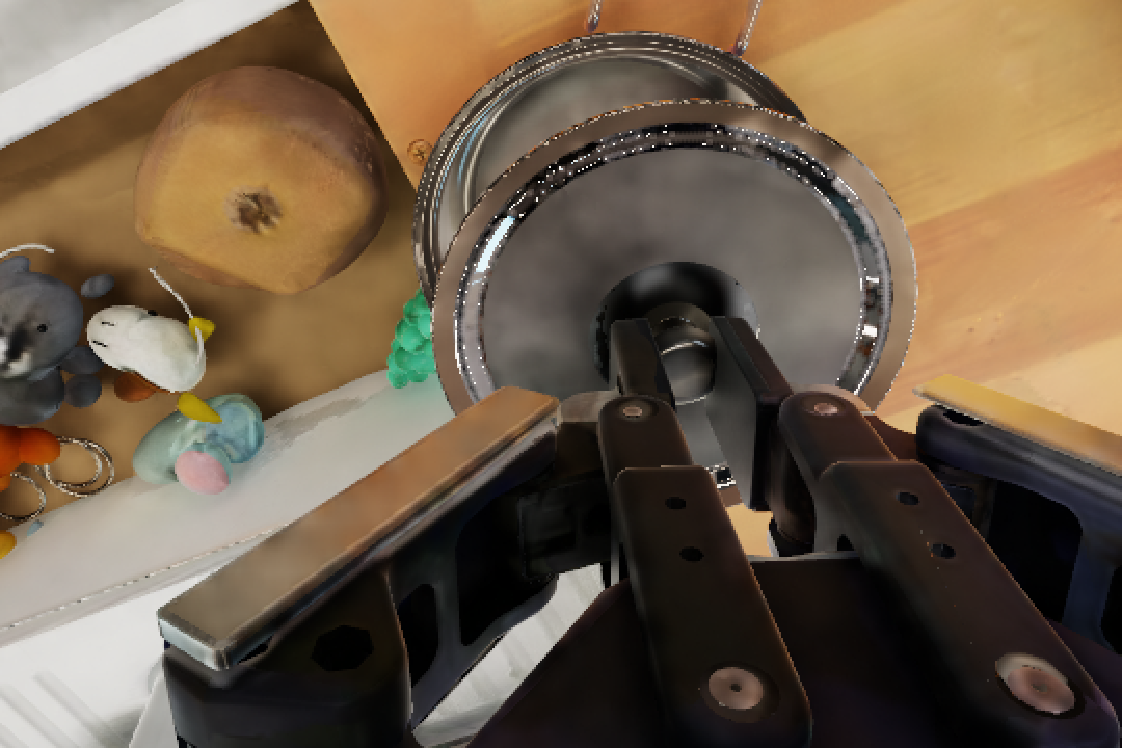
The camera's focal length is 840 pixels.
Set the gripper width for the brown round plush toy at (283,227): how wide is it? (in centimetres) Reply in plain English.
roughly 7.4 cm

What depth would a depth sensor at the camera report for the brown round plush toy at (283,227)? (in centimetres) Reply in plain English.
The camera is 27.0 cm from the brown round plush toy at (283,227).

